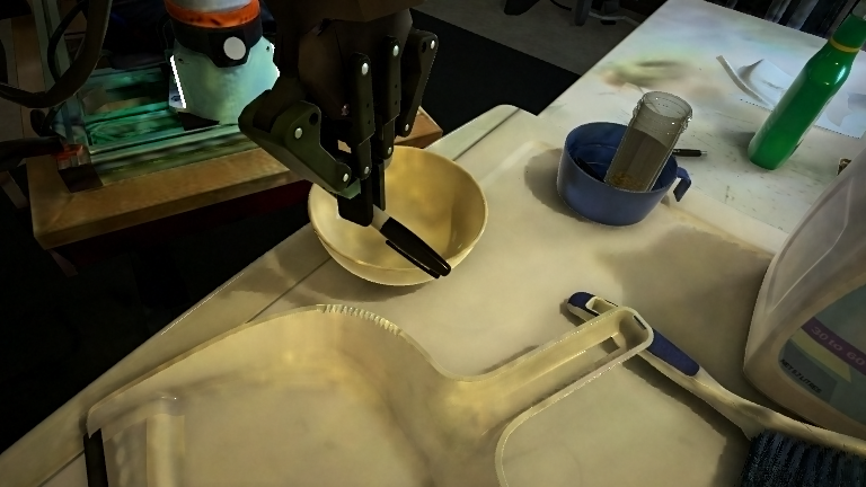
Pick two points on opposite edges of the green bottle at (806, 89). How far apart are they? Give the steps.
Actual size ~ 5.2 cm
Opposite edges: (793, 80), (827, 104)
Apparent size = sqrt((827 - 793)**2 + (104 - 80)**2) = 42 px
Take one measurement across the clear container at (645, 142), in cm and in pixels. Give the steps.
Actual size ~ 4.5 cm
Opposite edges: (625, 132), (670, 154)
Apparent size = sqrt((670 - 625)**2 + (154 - 132)**2) = 50 px
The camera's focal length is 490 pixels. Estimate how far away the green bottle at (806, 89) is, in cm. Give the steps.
Depth = focal length * actual size / apparent size = 490 * 5.2 / 42 = 60.7 cm
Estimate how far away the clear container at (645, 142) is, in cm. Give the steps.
Depth = focal length * actual size / apparent size = 490 * 4.5 / 50 = 44.1 cm
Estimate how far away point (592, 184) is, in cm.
44.1
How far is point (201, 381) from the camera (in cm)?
32.1
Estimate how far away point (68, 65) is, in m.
0.803
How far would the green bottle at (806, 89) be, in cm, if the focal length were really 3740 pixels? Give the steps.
Depth = focal length * actual size / apparent size = 3740 * 5.2 / 42 = 463.0 cm
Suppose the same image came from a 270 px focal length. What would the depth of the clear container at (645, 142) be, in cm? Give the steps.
Depth = focal length * actual size / apparent size = 270 * 4.5 / 50 = 24.3 cm
